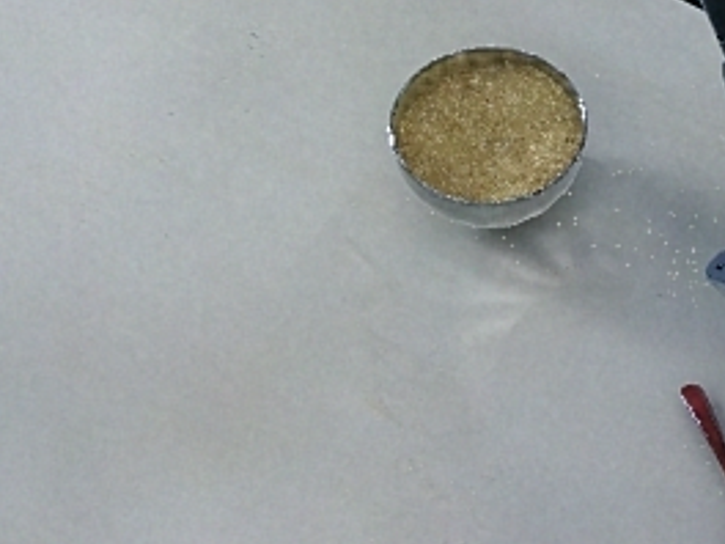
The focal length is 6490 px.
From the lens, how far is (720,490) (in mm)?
4392

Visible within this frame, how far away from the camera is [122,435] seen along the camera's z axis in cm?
444.0

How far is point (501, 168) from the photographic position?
450.7cm

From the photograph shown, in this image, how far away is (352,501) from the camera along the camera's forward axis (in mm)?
4400

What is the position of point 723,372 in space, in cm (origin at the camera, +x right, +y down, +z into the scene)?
(24.8, 6.9, 444.8)

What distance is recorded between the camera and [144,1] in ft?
15.285

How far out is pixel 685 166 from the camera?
4552 mm

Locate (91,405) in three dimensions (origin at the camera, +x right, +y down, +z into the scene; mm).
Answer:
(-186, 91, 4456)

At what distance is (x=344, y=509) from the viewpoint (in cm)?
439.6

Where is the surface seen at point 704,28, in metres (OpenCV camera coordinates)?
(0.244, -0.173, 4.622)

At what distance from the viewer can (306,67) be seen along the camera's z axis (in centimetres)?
461.8

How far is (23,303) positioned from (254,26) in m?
0.286

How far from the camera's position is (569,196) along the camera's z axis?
4.541m
